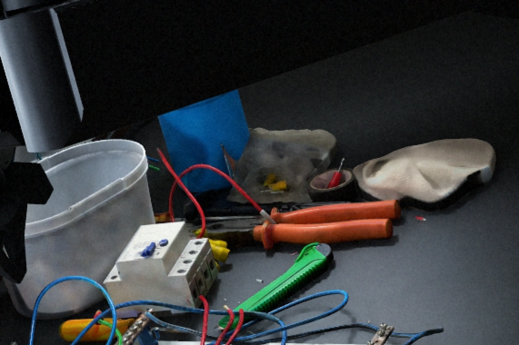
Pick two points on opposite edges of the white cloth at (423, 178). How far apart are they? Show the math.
Physical span ~ 14.1 cm
Edges: (357, 193), (495, 163)
Apparent span = sqrt((495 - 357)**2 + (193 - 163)**2) = 141 px
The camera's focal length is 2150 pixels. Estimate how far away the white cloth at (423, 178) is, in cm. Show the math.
Depth = focal length * physical span / apparent span = 2150 * 14.1 / 141 = 215.0 cm
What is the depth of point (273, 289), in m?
2.016
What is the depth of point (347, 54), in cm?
254.7
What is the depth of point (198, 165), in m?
2.154
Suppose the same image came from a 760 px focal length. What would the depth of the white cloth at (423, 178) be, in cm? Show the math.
Depth = focal length * physical span / apparent span = 760 * 14.1 / 141 = 76.0 cm
